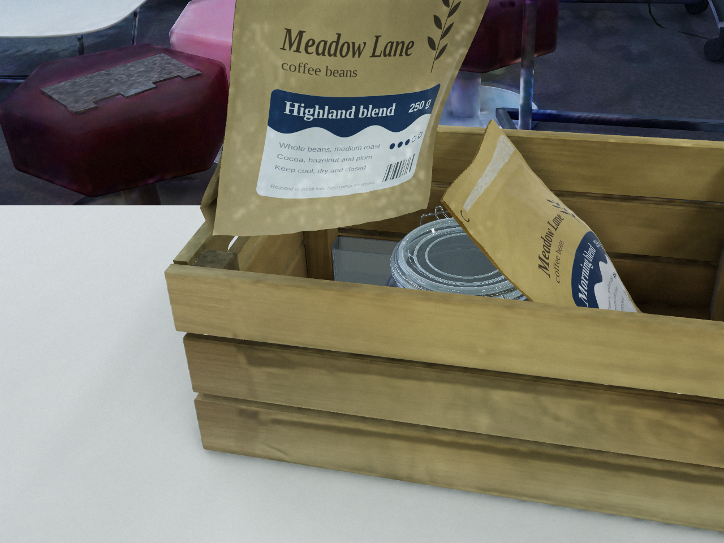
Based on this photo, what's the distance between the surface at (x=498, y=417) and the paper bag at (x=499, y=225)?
around 116 mm
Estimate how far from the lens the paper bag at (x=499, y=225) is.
around 550 mm
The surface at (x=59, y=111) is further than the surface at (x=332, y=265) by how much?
around 1289 mm
